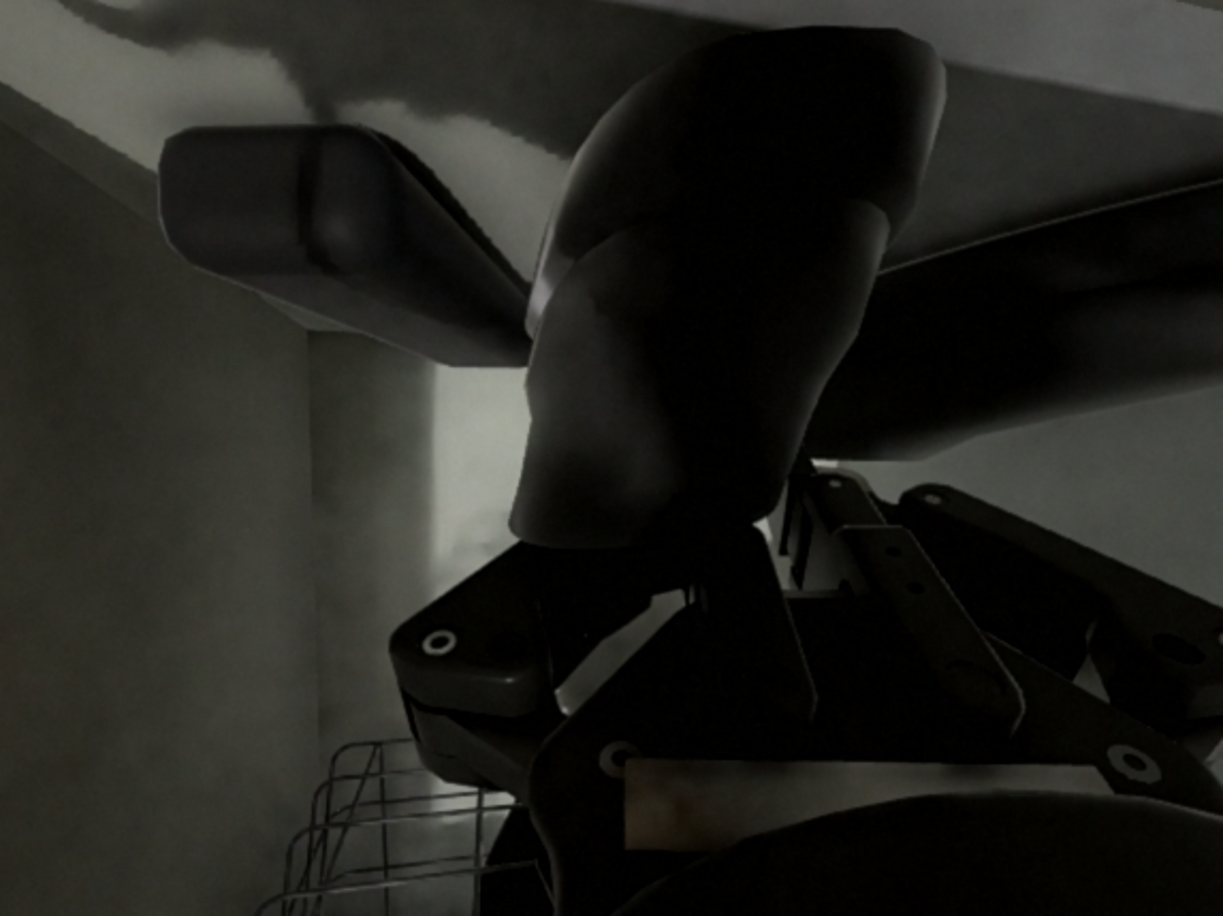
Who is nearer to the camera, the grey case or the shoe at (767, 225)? the shoe
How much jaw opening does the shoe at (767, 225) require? 48 mm
